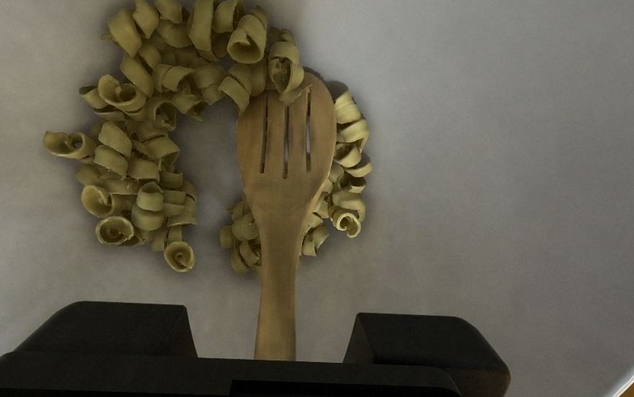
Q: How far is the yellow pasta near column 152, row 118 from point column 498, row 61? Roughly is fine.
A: 18 centimeters
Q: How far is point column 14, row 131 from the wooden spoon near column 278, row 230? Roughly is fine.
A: 14 centimeters
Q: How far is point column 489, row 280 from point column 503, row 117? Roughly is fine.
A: 6 centimeters
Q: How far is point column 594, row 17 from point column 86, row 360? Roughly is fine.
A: 13 centimeters
